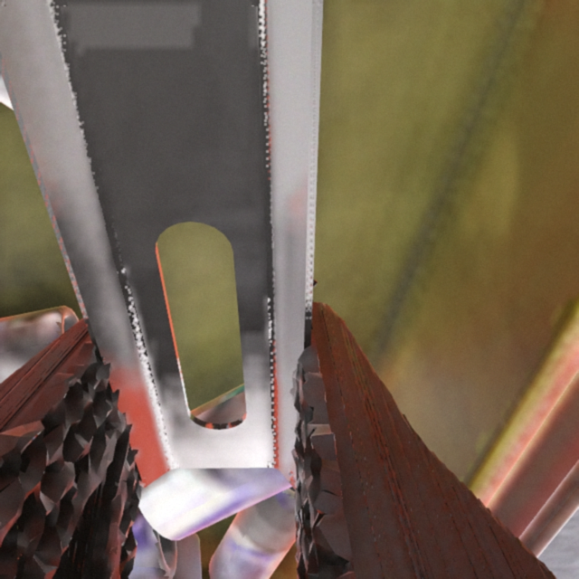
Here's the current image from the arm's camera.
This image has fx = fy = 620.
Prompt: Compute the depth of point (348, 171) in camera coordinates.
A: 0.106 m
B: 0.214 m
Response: A

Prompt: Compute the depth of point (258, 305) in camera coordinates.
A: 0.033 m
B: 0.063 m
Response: B

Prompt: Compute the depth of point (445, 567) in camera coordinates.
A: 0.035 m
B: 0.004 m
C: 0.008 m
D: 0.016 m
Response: A

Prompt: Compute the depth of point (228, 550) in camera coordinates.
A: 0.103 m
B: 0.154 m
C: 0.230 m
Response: B

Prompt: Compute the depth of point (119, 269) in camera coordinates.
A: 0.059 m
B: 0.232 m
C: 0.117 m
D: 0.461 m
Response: A

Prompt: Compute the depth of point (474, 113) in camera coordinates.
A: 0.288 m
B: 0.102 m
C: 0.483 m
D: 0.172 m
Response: B

